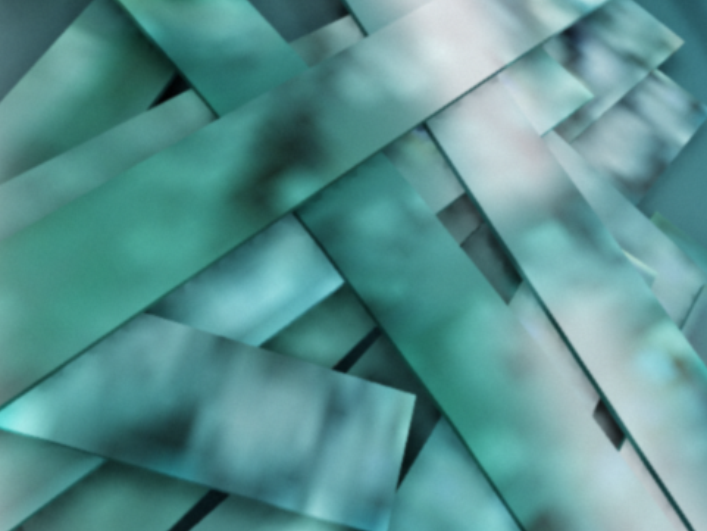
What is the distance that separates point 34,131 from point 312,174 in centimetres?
4.7

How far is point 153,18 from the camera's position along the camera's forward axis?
0.459 ft

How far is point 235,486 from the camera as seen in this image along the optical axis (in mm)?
105

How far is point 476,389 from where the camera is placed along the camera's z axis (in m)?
0.119

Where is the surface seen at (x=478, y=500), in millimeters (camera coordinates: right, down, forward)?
(19, 35, 113)

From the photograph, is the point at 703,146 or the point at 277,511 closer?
the point at 277,511

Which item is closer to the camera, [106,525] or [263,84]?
[106,525]

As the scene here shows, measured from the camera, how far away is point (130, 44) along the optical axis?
0.464ft

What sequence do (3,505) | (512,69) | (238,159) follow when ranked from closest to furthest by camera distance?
1. (3,505)
2. (238,159)
3. (512,69)

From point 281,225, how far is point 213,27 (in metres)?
0.043

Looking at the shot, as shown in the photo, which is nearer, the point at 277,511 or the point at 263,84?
the point at 277,511

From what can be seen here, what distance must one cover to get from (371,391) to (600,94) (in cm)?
9.1

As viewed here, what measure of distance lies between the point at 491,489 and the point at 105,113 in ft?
0.296

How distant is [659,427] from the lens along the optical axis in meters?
0.122

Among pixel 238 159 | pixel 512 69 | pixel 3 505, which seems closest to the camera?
pixel 3 505

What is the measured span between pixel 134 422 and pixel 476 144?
78 millimetres

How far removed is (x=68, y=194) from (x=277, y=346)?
41mm

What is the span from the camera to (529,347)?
124mm

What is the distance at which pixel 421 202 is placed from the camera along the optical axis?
5.24 inches

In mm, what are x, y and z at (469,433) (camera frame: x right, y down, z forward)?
(18, 26, 115)

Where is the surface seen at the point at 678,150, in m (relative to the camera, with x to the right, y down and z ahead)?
(0.073, -0.026, 0.163)

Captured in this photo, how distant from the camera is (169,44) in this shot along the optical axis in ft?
0.453

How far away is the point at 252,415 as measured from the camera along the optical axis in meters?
0.110
